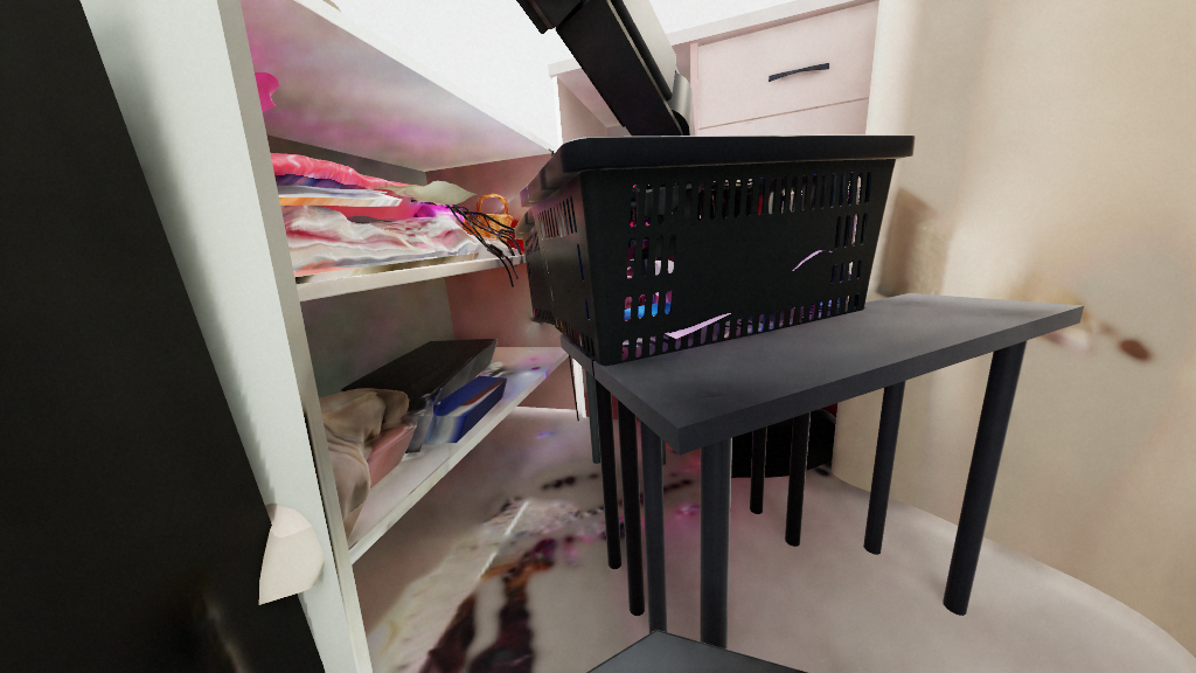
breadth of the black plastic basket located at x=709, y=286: 21.0 cm
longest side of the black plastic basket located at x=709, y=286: 43.6 cm
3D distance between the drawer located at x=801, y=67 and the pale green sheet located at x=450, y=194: 78.5 cm
